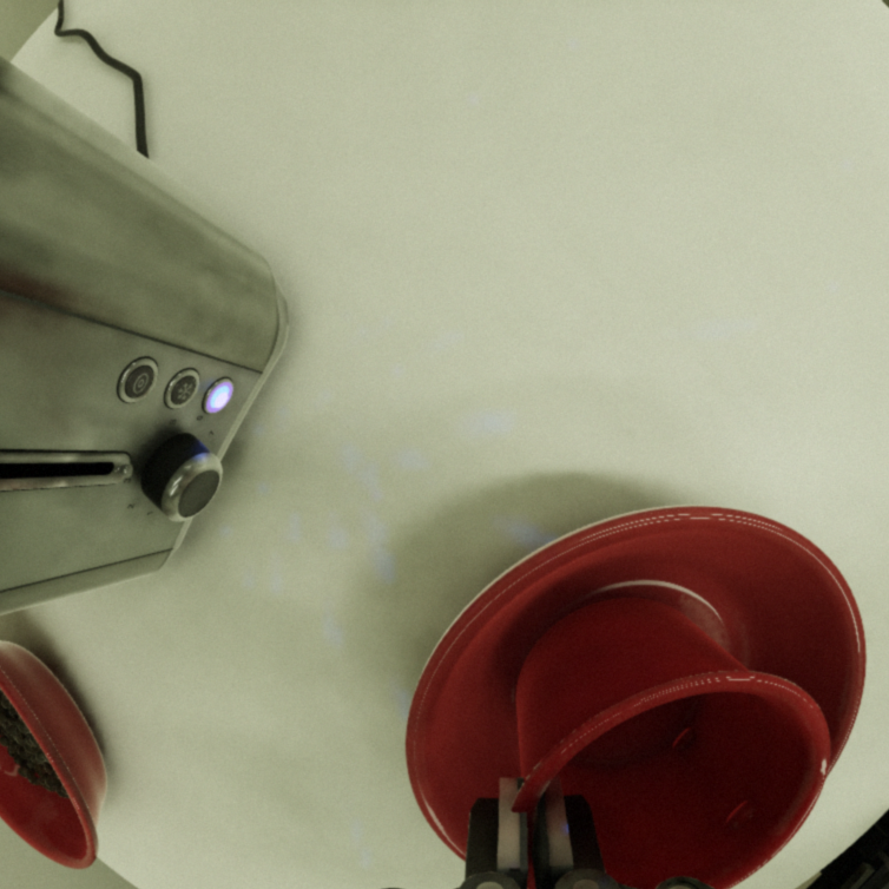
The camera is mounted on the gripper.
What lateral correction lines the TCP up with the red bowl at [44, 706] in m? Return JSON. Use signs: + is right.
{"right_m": -0.245}
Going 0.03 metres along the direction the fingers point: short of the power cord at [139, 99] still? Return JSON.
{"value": true}
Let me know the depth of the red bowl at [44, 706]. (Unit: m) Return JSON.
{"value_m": 0.148}
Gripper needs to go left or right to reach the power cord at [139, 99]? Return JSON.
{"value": "left"}
